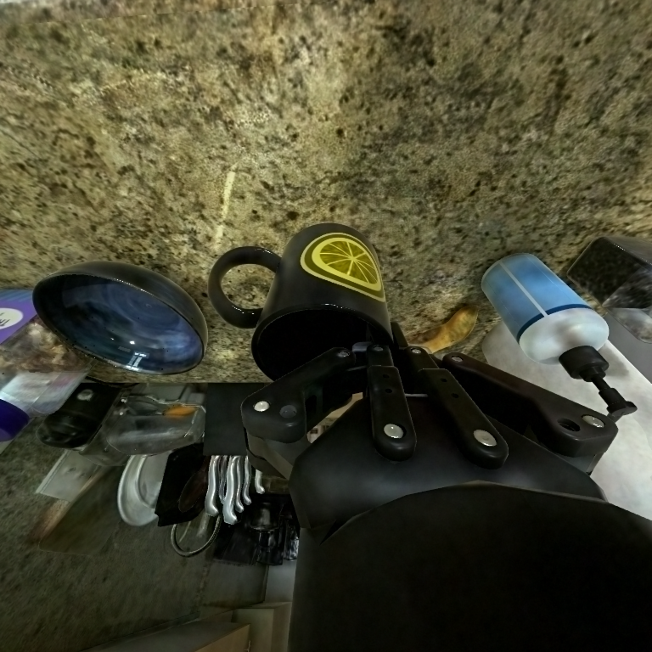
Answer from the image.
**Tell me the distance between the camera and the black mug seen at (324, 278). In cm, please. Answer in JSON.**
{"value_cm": 13.5}

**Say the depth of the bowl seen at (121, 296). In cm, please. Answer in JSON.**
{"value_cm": 35.6}

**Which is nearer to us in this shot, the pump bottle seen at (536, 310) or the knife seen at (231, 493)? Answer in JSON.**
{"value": "pump bottle"}

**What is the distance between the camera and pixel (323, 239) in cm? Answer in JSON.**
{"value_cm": 16.7}

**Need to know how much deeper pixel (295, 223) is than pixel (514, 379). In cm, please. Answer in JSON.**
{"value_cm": 18.2}

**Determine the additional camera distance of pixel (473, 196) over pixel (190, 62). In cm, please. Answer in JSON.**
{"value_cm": 6.3}

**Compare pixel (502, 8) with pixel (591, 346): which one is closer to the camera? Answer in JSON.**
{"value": "pixel (502, 8)"}

